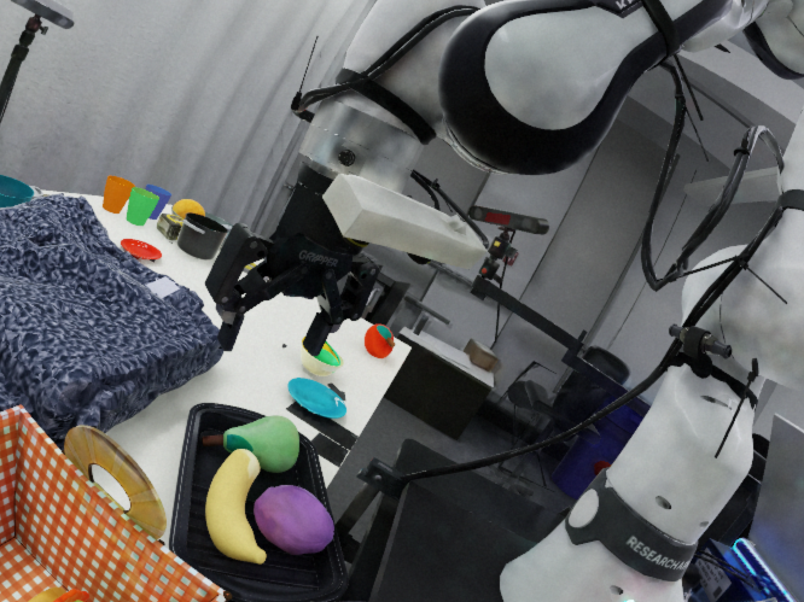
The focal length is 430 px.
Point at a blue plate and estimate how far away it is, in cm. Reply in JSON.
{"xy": [321, 407], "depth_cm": 62.4}
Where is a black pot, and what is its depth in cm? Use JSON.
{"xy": [207, 244], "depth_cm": 95.8}
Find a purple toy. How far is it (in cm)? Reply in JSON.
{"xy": [290, 518], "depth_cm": 31.4}
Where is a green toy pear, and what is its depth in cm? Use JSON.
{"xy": [267, 438], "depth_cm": 41.0}
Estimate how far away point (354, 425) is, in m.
0.632
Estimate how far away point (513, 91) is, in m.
0.182
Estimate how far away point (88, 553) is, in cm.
18.8
